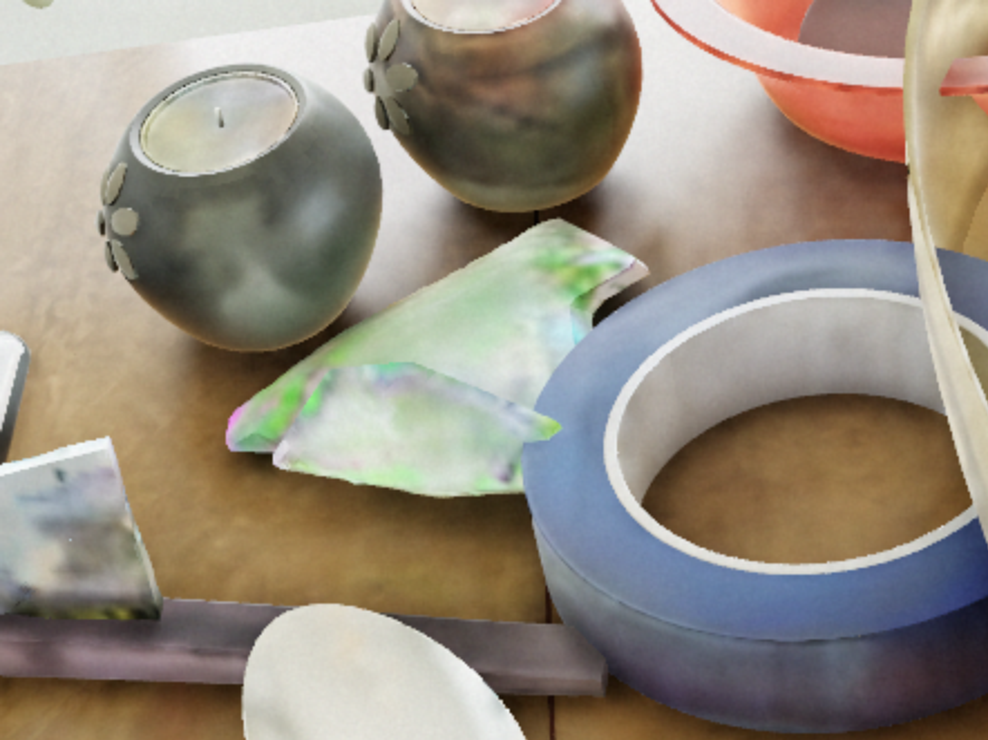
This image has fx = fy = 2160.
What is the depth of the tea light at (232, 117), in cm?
46.7
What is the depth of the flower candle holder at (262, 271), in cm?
47.1
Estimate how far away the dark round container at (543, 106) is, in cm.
50.5
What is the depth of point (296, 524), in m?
0.458
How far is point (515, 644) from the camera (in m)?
0.415
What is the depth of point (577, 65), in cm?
48.7
